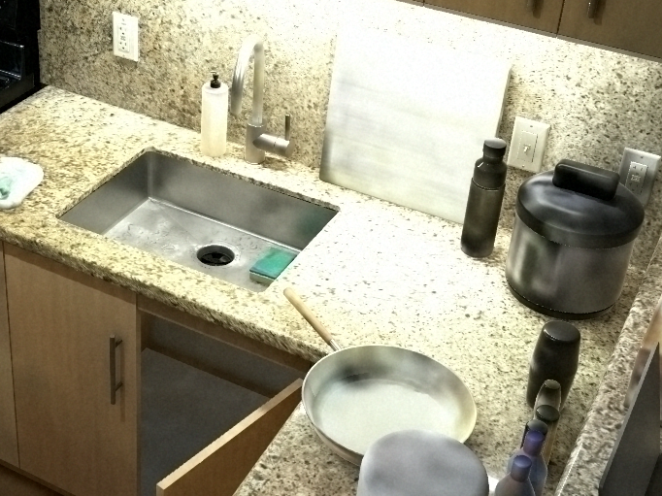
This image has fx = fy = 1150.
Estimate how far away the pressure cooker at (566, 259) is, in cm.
224.9
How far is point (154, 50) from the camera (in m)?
2.829
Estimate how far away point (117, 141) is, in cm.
281.1
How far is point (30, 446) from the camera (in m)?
2.831
